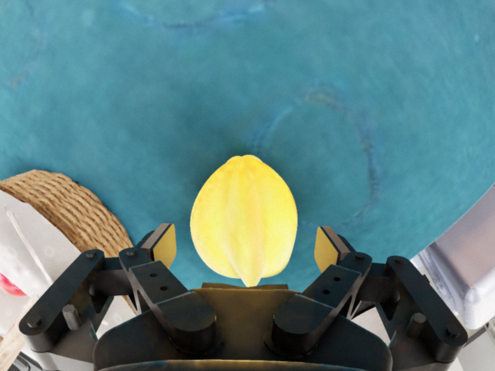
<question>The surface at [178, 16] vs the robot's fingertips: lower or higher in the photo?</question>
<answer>The surface at [178, 16] is higher in the photo.</answer>
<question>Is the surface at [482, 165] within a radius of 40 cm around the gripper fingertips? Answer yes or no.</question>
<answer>yes</answer>
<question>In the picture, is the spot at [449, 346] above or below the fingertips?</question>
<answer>The spot at [449, 346] appears below the fingertips in the picture.</answer>
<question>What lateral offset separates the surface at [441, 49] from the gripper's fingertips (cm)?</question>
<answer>15.4 cm to the right, more or less.</answer>
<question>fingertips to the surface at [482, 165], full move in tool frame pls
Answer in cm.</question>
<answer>The fingertips will meet the surface at [482, 165] after a gripper-frame move of 24.2 cm to the right, 4.7 cm up and 3.8 cm forward.</answer>
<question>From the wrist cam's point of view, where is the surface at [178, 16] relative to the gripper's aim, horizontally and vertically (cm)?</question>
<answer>That's 4.4 cm to the left and 14.2 cm up.</answer>
